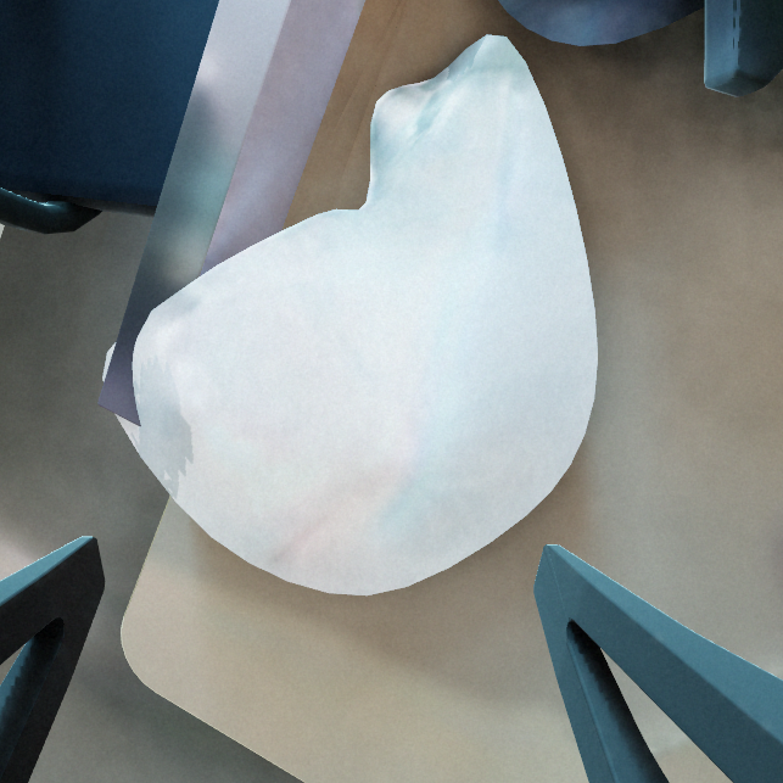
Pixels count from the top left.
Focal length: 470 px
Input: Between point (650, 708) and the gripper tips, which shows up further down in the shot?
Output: point (650, 708)
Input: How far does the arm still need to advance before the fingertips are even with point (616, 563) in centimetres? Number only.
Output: 9.7
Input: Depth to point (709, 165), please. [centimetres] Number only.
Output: 20.7
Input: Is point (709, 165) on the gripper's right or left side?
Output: right
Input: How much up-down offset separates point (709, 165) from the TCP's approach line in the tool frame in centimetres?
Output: up 8.1
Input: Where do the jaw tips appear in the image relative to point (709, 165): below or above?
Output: below
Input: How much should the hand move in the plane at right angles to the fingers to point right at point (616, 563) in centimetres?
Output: right 13.9, down 10.4
